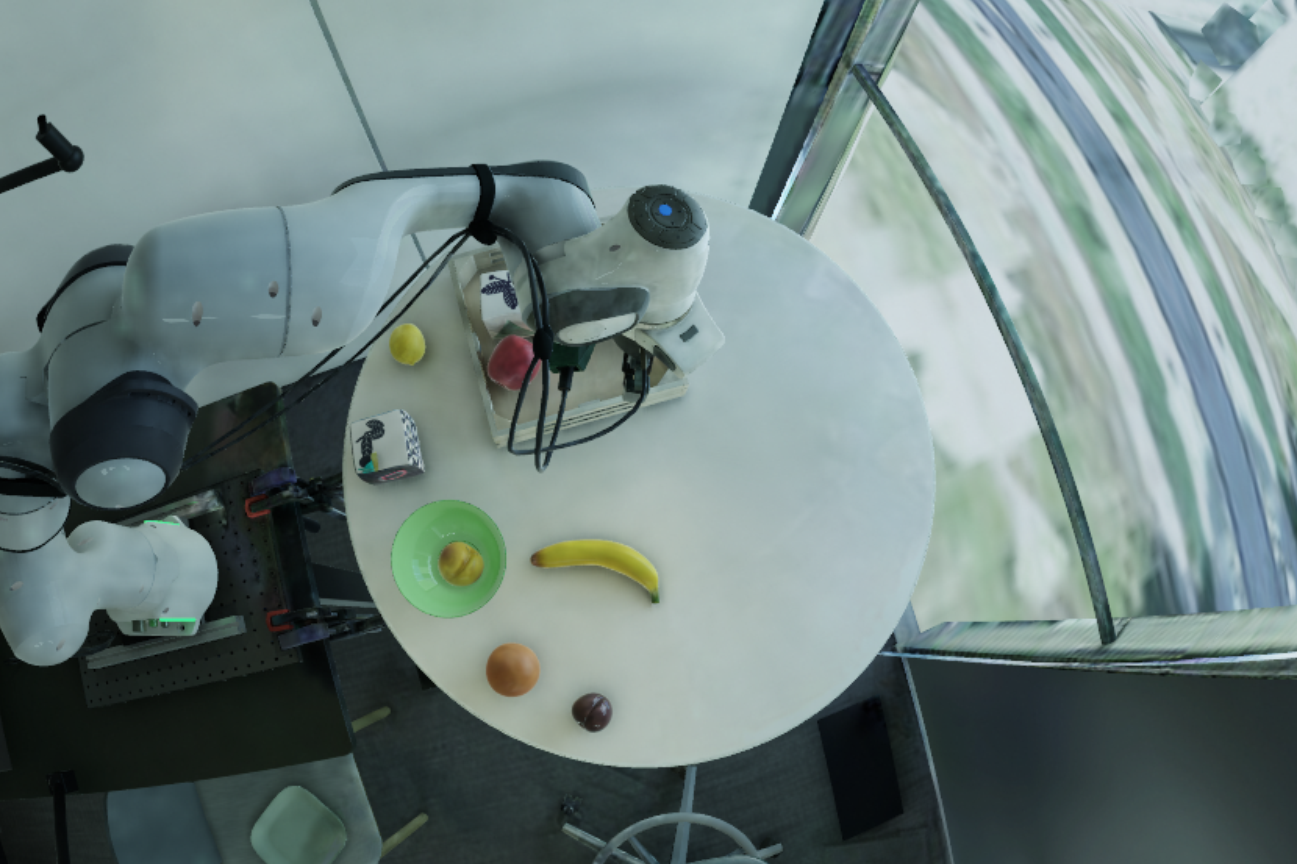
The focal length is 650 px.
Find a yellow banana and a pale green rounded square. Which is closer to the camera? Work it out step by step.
Yellow banana: pixel (622, 563), depth ≈ 85.4 cm
Pale green rounded square: pixel (297, 844), depth ≈ 135.5 cm
Compare the depths: 85.4 < 135.5
Closer to the camera: yellow banana
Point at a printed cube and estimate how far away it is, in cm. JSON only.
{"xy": [383, 435], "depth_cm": 84.5}
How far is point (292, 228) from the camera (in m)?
0.373
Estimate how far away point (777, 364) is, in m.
0.952
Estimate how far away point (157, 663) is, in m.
0.862
